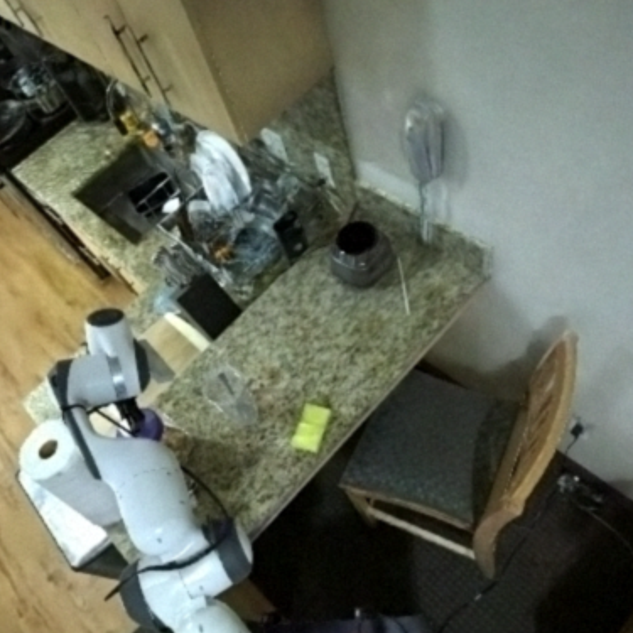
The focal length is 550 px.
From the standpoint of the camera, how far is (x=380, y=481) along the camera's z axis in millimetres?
1636

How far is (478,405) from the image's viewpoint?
1682mm

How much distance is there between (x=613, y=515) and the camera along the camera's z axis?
1982 mm

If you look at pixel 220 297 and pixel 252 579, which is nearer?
pixel 220 297

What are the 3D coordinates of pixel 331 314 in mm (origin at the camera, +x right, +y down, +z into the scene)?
(44, -2, 1586)

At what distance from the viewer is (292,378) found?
150.0 centimetres

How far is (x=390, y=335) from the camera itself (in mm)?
1506

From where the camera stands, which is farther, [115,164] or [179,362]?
[115,164]

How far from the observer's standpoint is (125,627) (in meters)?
2.144

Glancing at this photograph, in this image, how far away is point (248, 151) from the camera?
202.7 cm

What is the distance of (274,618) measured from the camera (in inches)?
55.80

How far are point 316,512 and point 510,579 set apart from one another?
775mm

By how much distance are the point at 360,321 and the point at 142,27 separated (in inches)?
34.02

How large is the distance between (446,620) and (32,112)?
8.955 ft

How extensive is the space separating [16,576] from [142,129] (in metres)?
2.053

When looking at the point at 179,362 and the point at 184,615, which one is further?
the point at 179,362

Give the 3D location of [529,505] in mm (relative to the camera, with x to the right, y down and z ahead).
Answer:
(813, 724, 2063)
